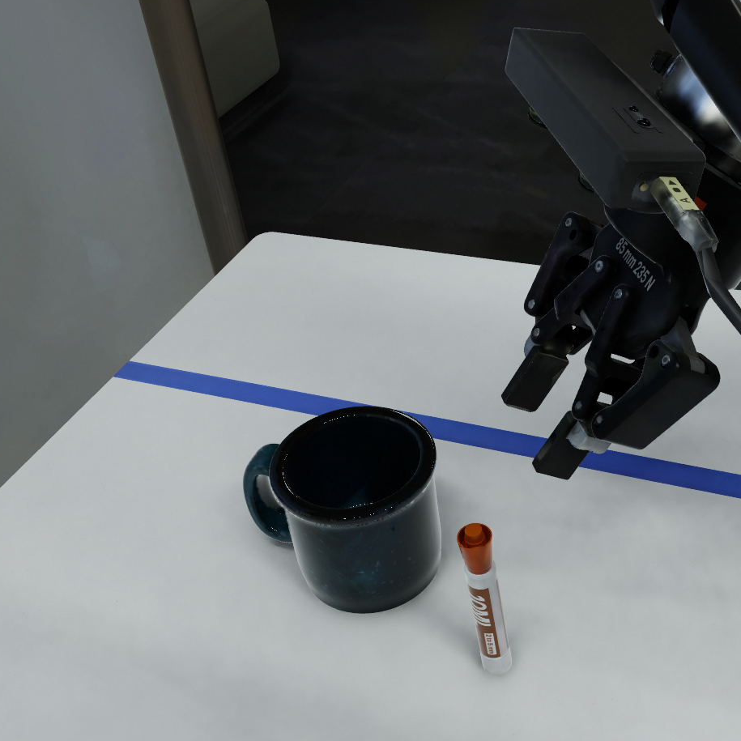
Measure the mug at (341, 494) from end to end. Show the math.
Physical size ≈ 12.9 cm
Edge pixels: (336, 409), (348, 612)
Apparent size = √((348 - 336)² + (612 - 409)²) = 203 px
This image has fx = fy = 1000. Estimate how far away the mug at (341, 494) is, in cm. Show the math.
Depth = focal length × physical size / apparent size = 1000 × 12.9 / 203 = 63.5 cm
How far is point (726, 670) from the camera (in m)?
0.579
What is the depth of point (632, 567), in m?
0.647
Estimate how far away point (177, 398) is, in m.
0.832
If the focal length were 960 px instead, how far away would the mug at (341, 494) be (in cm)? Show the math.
Depth = focal length × physical size / apparent size = 960 × 12.9 / 203 = 61.0 cm
